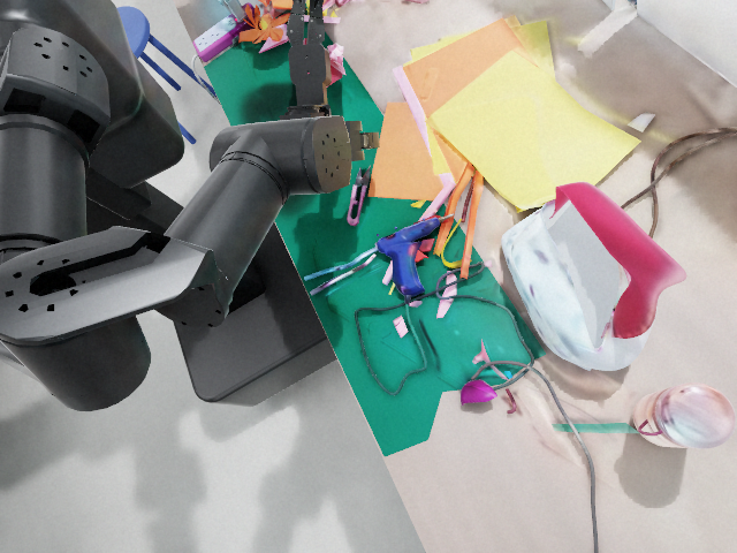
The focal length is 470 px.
### What is the depth value of the purple power strip near (223, 36)?
42.8 in

### Find the distance between the yellow sheet near (514, 116) and the pink handled thread snips near (364, 184).
11.4 in

### What distance is there between the purple power strip near (223, 36) and the white basket near (586, 316)?
38.4 in

### Quick one: the spot at pixel (126, 476) or the yellow sheet near (514, 116), which is farther out from the camera?
the spot at pixel (126, 476)

### Depth of the white basket near (586, 316) from the viewer?
27.4 in

### Looking at this photo, what's the depth of the pink handled thread snips near (364, 184)?
34.6 in

